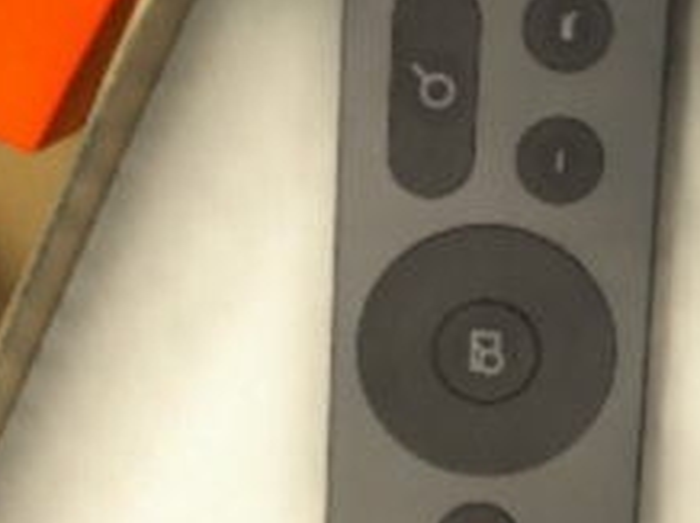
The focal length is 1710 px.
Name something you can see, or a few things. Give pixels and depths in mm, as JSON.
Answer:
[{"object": "dark grey remote", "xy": [476, 181], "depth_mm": 254}]

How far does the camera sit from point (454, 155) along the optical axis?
25.3 cm

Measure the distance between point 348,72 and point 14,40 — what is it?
0.159 ft

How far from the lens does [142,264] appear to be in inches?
10.63

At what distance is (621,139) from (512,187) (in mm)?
18

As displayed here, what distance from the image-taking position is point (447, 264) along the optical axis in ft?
0.841

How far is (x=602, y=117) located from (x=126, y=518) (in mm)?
99

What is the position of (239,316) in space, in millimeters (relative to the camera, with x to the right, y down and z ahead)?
(-17, 8, 270)

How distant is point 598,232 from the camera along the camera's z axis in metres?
0.253

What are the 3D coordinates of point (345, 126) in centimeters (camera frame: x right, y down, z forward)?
(-0.1, -2.0, 25.4)

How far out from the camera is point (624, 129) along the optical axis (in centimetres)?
25.0

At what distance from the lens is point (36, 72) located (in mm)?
233

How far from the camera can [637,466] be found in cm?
26.0

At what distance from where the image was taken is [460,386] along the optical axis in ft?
0.853

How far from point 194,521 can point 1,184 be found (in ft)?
0.200
